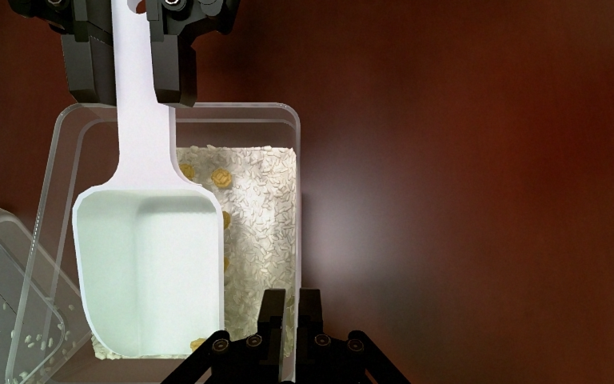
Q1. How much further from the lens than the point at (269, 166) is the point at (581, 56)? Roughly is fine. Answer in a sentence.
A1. In this image, the point at (581, 56) is behind the point at (269, 166) by roughly 5 in.

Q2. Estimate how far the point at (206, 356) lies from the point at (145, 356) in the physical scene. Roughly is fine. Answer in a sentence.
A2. The Euclidean distance from the point at (145, 356) to the point at (206, 356) measures 3 in.

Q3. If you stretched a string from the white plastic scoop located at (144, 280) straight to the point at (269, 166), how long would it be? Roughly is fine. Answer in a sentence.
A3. The vector from the white plastic scoop located at (144, 280) to the point at (269, 166) has a length of 3 in.

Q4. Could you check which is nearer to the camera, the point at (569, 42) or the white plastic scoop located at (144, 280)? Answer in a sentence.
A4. Between the point at (569, 42) and the white plastic scoop located at (144, 280), the one that comes first in depth is the white plastic scoop located at (144, 280).

